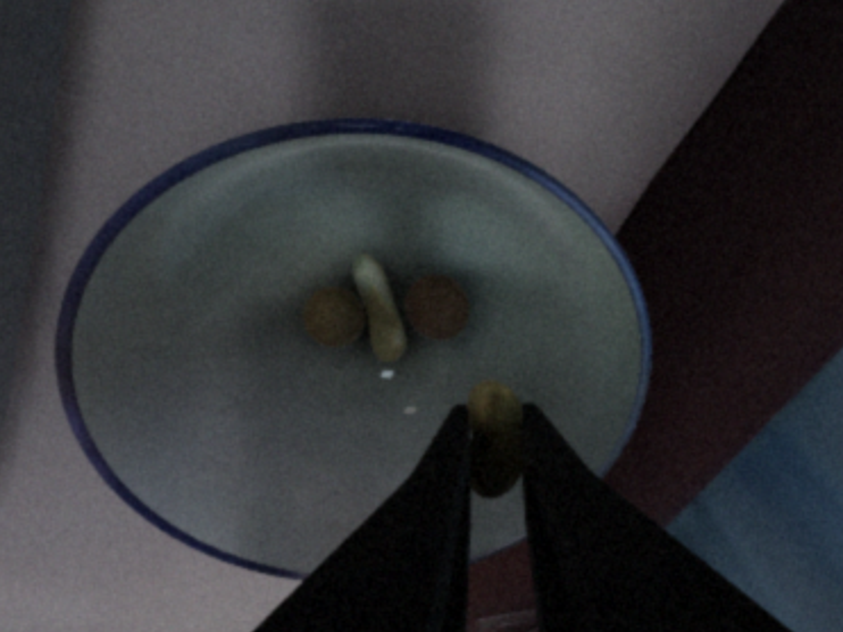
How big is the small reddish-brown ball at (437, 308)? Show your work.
Physical size ≈ 2.2 cm
Edges: (437, 275), (437, 341)
Size in pixels = 341 − 275 = 66 px
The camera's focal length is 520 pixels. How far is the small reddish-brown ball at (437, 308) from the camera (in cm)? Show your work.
Distance from the camera = focal length × physical size / size in pixels = 520 × 2.2 / 66 = 17.3 cm
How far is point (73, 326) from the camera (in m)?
0.10
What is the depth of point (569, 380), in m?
0.17
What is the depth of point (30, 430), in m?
0.20
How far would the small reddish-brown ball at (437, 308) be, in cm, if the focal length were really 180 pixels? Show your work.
Distance from the camera = focal length × physical size / size in pixels = 180 × 2.2 / 66 = 6.0 cm
